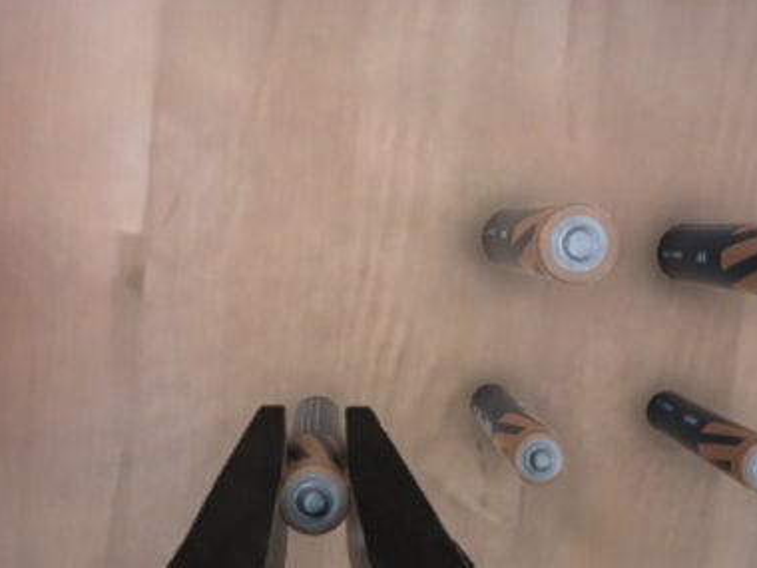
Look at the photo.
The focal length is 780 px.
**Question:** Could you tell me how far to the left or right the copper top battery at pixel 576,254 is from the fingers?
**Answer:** Right 1.7in

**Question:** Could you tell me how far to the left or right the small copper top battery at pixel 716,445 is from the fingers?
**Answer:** Right 3.1in

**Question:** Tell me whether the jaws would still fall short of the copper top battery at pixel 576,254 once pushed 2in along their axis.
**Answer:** No

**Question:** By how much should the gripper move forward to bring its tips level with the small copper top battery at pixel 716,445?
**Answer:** Approximately 0.6in

